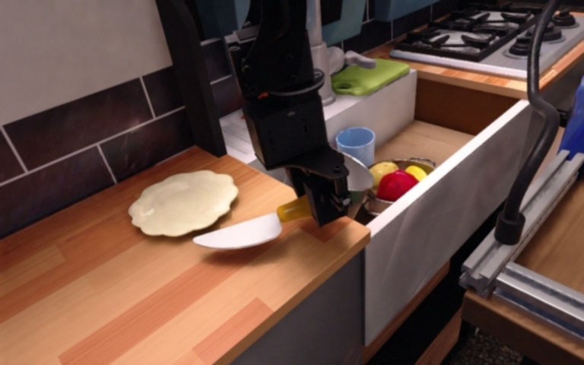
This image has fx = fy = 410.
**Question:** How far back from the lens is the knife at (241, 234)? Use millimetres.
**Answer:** 304

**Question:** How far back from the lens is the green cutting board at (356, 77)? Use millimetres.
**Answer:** 569

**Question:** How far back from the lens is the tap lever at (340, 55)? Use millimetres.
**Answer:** 520

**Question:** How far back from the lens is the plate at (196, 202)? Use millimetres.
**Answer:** 372

